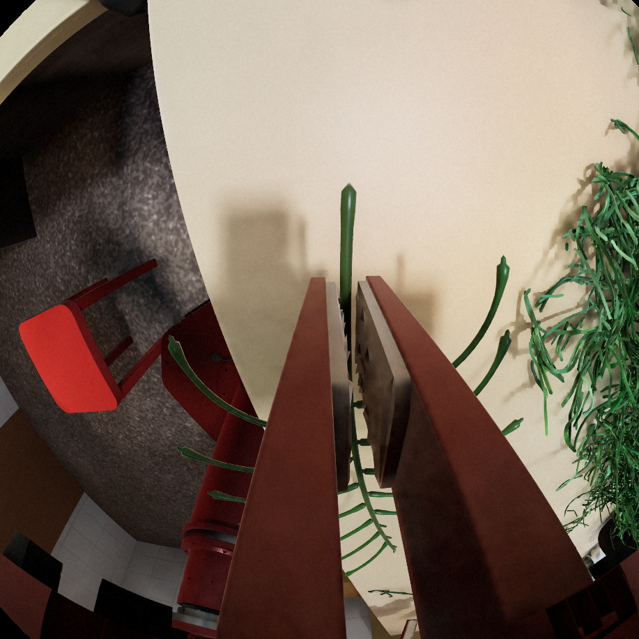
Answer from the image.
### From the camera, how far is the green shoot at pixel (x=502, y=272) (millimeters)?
63mm

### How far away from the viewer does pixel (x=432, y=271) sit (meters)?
0.127m

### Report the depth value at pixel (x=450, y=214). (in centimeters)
11.6cm

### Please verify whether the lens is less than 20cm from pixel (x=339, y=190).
yes

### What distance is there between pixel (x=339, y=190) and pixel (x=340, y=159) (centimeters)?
1.3cm

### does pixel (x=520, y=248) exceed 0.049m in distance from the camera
yes

